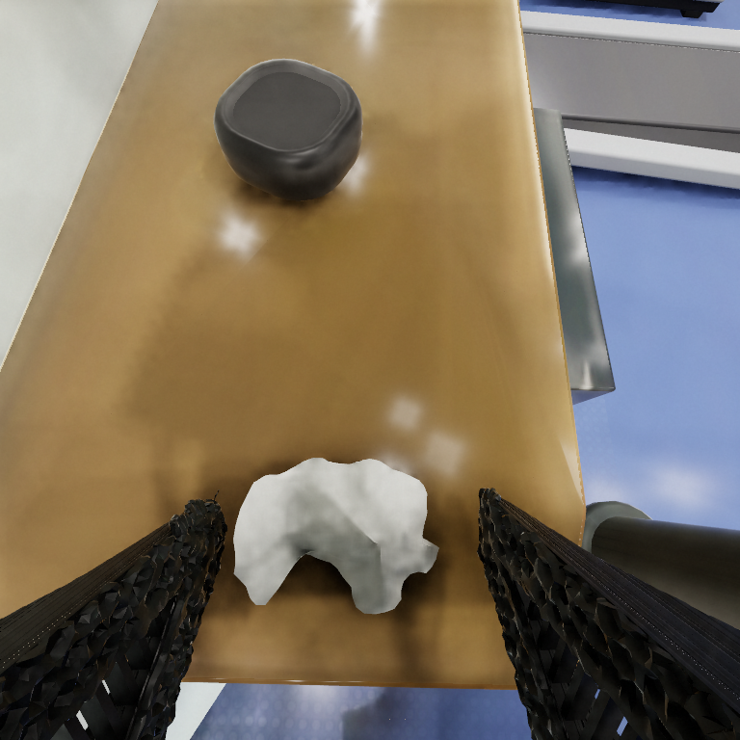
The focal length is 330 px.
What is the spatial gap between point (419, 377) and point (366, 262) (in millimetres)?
53

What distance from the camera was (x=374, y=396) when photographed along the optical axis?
0.390 feet

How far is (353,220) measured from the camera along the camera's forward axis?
14.3 cm

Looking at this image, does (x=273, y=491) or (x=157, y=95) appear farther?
(x=157, y=95)

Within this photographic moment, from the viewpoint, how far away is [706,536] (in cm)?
8.2

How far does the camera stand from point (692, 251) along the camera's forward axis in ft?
4.42

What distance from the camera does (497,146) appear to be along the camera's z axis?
15.8 centimetres

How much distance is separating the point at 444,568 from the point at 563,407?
6.8 cm

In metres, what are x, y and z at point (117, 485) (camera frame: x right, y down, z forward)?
(-0.082, 0.037, 0.107)

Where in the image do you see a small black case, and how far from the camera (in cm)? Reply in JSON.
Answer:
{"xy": [306, 149], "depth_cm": 12.4}

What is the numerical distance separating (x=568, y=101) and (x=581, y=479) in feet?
6.17

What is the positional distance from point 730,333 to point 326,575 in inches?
69.71

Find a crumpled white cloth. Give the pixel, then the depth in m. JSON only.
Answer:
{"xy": [326, 516], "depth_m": 0.086}

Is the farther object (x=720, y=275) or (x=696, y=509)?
(x=720, y=275)

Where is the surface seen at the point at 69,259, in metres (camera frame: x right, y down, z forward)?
(-0.120, -0.044, 0.133)

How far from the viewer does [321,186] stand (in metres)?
0.14

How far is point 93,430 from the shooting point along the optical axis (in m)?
0.11

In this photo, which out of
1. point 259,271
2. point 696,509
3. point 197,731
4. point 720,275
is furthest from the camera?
point 720,275

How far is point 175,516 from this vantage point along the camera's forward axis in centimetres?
7.3
